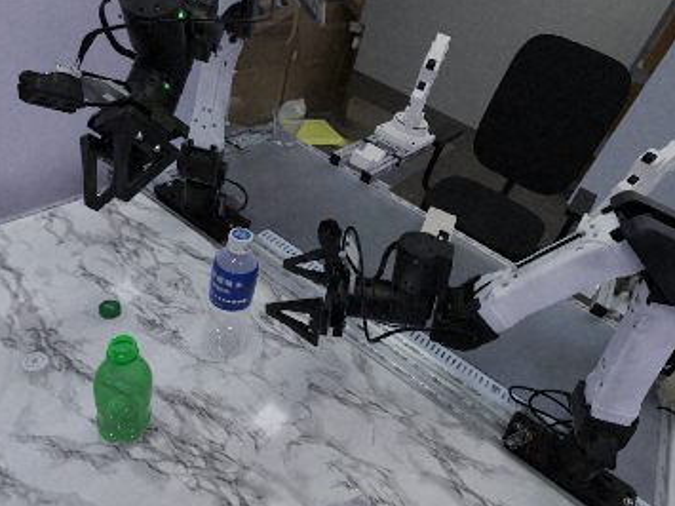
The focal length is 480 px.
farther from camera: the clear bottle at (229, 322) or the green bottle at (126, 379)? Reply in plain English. The clear bottle, I'd say.
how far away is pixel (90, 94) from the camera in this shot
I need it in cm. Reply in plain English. 50.1 cm from the camera.
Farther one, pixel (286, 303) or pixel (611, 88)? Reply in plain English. Farther: pixel (611, 88)
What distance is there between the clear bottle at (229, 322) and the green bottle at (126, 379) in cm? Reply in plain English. 18.0 cm
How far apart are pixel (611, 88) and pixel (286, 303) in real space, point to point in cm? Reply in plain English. Approximately 174.1 cm.
